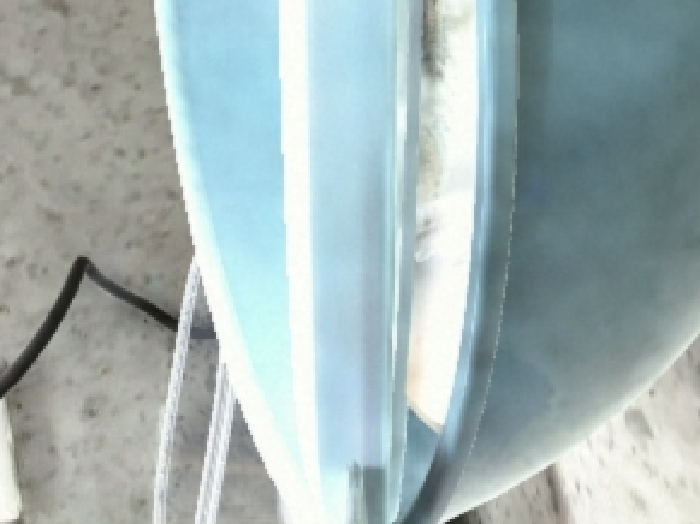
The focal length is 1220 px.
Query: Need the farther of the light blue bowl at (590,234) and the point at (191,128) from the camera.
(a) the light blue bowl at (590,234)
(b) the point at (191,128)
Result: (b)
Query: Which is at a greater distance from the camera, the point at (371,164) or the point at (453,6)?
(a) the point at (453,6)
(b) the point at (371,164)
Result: (a)
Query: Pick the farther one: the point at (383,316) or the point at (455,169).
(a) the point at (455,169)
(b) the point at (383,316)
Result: (a)
